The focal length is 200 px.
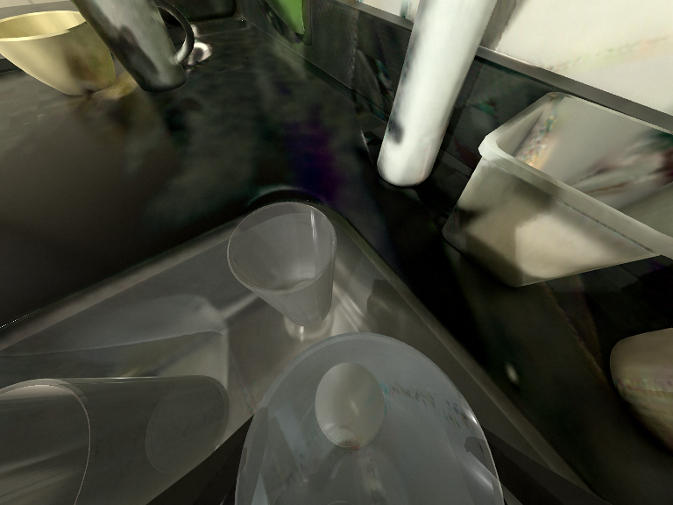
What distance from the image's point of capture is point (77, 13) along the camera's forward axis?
250 millimetres

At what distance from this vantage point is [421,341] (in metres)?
0.159

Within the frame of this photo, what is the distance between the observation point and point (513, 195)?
0.098m

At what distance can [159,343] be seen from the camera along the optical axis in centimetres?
21.4

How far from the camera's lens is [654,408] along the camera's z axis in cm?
9.6

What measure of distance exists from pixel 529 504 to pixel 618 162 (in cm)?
17.7

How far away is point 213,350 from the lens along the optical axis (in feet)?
0.810

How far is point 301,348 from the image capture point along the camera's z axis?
0.249 meters

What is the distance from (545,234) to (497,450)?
9.5 centimetres

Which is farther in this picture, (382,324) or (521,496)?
(382,324)

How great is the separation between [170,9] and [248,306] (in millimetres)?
353

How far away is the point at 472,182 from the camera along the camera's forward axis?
0.112 metres

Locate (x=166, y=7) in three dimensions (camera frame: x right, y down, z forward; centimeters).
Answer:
(-19.0, -27.3, 22.1)

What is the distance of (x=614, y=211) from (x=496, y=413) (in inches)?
5.02

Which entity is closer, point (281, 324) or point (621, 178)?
point (621, 178)

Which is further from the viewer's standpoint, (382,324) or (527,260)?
(382,324)

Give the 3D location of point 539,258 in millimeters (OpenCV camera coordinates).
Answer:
(110, 3, 107)

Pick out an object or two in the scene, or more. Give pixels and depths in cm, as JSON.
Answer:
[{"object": "tall glass", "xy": [296, 239], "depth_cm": 19.4}, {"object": "mug", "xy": [149, 51], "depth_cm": 23.5}, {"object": "plastic tub", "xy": [571, 168], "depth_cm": 13.1}, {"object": "white bottle", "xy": [442, 49], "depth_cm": 10.9}]
